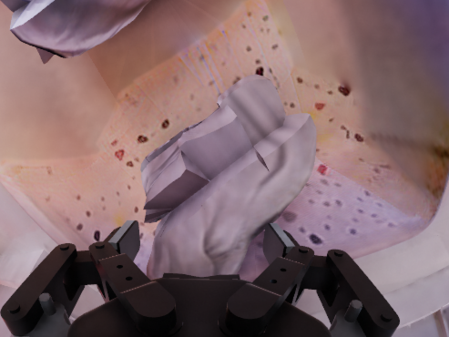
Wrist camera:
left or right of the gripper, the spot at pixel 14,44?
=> Should be left.
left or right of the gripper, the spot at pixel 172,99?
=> Should be left.
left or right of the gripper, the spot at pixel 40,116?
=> Should be left.
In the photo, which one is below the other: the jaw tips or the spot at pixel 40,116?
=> The jaw tips appear below the spot at pixel 40,116 in the photo.
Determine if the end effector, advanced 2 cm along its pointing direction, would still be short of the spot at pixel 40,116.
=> yep
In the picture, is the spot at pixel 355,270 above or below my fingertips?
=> In the picture, the spot at pixel 355,270 is below the fingertips.
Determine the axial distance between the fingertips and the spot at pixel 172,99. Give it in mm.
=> It's 71 mm.
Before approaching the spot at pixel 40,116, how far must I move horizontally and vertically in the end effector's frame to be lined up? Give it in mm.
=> You'd move 154 mm to the left and 94 mm up.
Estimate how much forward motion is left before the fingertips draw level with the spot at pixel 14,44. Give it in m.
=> The spot at pixel 14,44: 0.019 m.
